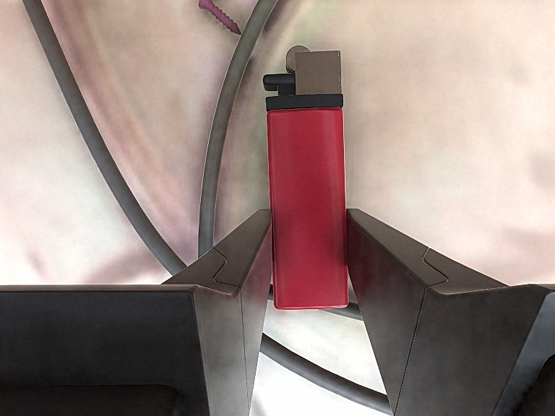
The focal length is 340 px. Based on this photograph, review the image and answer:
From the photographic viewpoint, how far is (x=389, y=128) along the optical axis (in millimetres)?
128

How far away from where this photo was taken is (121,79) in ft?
0.425

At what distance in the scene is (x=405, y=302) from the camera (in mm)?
68

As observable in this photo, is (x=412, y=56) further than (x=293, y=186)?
Yes

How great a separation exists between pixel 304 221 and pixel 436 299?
0.051 meters

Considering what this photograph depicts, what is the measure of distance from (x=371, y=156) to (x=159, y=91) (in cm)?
8.3

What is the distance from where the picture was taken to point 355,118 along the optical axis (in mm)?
128

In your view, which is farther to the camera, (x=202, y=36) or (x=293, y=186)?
(x=202, y=36)

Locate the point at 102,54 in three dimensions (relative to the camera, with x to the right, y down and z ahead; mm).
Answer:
(-66, -58, 129)

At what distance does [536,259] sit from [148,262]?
0.148 m

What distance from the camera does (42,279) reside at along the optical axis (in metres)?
0.135

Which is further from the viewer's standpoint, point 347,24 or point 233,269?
point 347,24

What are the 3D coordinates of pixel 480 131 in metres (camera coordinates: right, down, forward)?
(0.075, -0.028, 0.127)

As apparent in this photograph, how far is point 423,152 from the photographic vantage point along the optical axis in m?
0.128

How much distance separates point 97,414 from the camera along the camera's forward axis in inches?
1.57

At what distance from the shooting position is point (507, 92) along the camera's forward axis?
12.6 centimetres

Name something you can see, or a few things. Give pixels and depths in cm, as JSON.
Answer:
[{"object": "power cord", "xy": [95, 144], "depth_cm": 11.3}, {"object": "red lighter", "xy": [298, 193], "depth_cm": 10.4}, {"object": "stray screw", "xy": [230, 23], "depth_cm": 12.3}]

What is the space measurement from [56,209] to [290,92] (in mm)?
101
